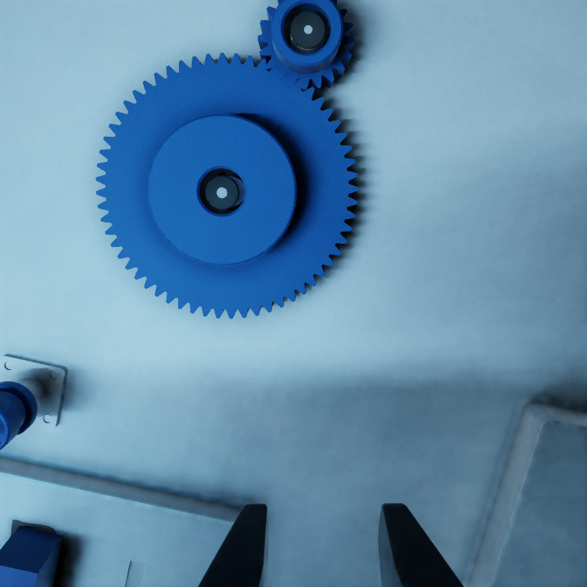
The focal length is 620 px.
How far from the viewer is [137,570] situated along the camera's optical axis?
16.8 centimetres

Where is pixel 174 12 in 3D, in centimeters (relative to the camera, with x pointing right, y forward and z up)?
(-2.9, 14.9, 6.8)

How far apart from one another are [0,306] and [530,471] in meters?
0.143

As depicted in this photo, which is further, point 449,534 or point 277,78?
point 449,534

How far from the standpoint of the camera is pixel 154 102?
0.470ft

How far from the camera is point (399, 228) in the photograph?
0.520 ft

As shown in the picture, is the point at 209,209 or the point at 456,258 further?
the point at 456,258

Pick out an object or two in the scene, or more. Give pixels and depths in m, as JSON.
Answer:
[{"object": "large blue gear", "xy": [202, 266], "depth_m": 0.150}]

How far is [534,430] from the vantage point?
0.513 ft

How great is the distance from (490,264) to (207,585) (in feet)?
0.353

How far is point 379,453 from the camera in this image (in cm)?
16.9

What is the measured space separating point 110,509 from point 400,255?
0.102 metres

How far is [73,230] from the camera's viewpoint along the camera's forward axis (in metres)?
0.159

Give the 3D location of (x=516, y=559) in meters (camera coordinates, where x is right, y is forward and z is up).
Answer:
(0.058, 0.160, -0.069)

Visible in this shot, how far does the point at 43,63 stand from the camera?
0.497 feet

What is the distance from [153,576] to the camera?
167mm

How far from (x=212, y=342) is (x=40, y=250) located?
0.050 metres

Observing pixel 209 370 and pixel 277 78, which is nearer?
pixel 277 78
